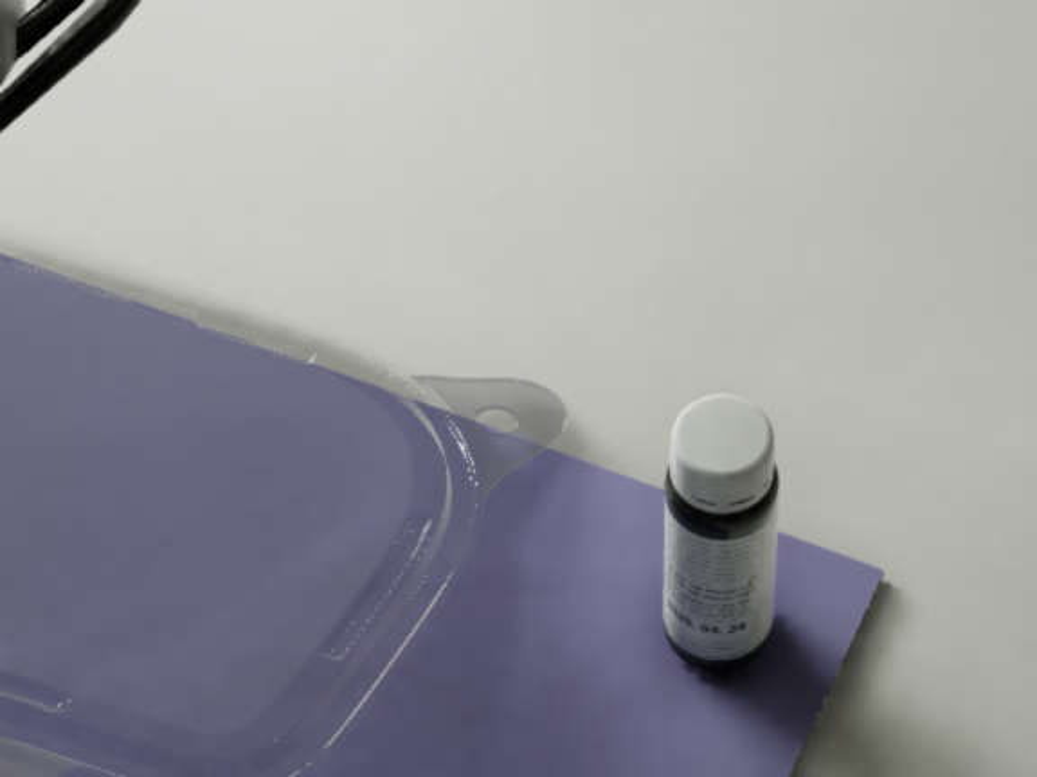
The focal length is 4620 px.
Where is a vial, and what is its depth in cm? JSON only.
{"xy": [706, 571], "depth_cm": 96.5}
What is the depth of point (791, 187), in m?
1.077
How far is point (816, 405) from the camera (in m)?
1.044
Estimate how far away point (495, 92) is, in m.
1.092
